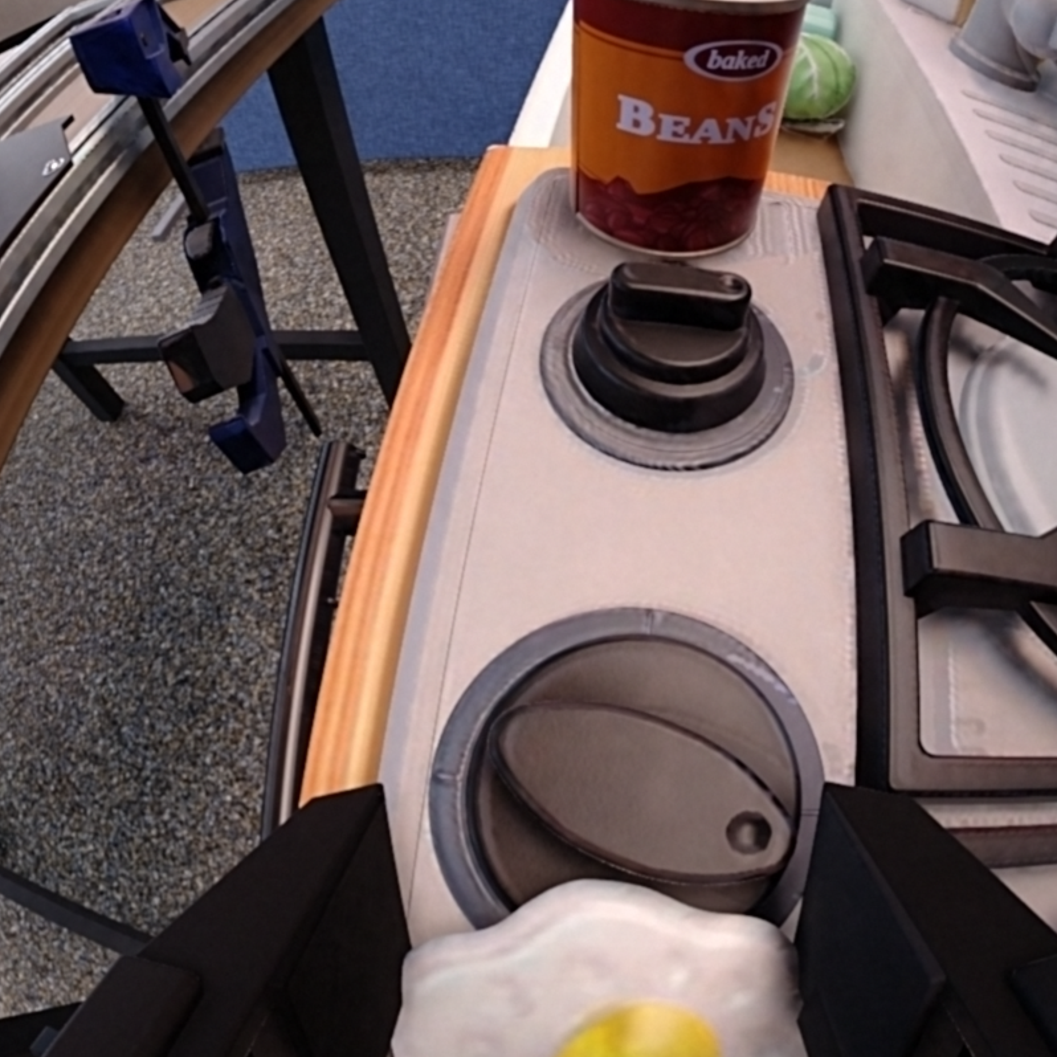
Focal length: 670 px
Query: Tell me the width of the knob at (704, 337) in the real world.
(1) 5.6 cm (2) 3.5 cm
Result: 2
Query: Tell me the distance from the viewpoint to the tap lever at (1032, 17).
(1) 16.8 cm (2) 48.5 cm (3) 28.5 cm (4) 82.5 cm
Result: 1
Query: distance camera the knob at (704, 337)
(1) 5.8 cm (2) 10.8 cm
Result: 2
